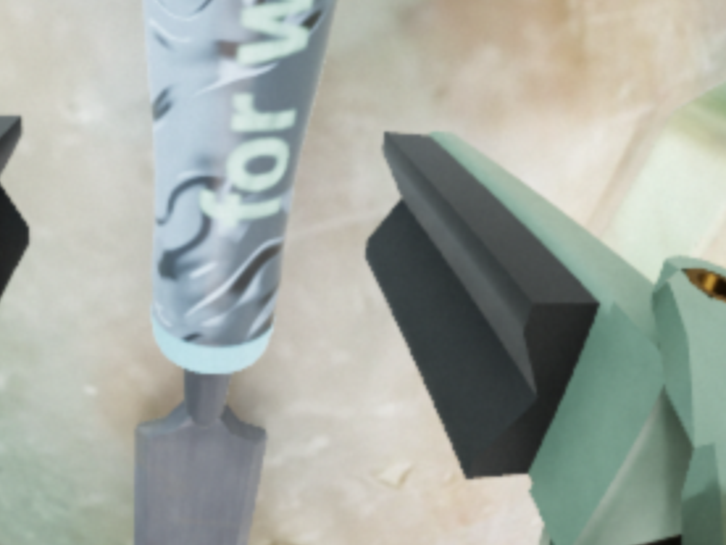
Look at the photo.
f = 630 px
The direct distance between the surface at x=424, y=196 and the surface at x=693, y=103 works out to 11cm.
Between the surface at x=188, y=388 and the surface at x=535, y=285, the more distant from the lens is the surface at x=188, y=388.
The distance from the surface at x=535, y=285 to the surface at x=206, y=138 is 6cm.
